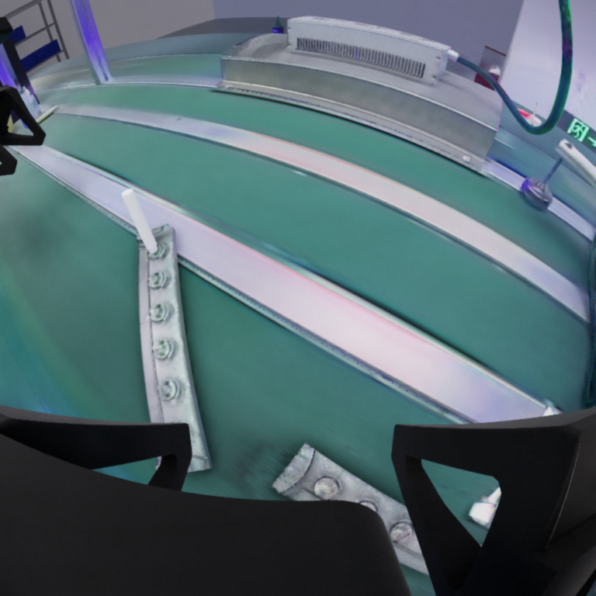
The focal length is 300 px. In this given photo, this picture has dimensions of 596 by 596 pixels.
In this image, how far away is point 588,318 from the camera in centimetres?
22.9

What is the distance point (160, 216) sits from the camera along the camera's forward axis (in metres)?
0.289

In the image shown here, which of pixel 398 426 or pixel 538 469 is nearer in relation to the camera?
pixel 538 469

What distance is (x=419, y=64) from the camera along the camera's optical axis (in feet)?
1.080

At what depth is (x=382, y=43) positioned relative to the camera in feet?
1.083

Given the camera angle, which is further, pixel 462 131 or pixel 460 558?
pixel 462 131

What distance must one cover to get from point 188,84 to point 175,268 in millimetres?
518

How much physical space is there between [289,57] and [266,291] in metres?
0.430

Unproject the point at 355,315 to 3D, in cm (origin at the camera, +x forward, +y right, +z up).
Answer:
(23.2, 4.6, -1.4)

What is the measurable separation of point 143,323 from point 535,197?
1.593ft

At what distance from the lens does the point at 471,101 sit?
0.317 meters

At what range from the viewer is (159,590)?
1.1cm

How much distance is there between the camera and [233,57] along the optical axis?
0.420m

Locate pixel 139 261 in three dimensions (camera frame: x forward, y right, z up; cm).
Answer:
(25.2, -15.0, 3.4)

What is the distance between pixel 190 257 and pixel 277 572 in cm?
27.1

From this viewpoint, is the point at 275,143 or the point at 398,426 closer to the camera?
the point at 398,426

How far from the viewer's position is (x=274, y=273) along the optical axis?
251 mm
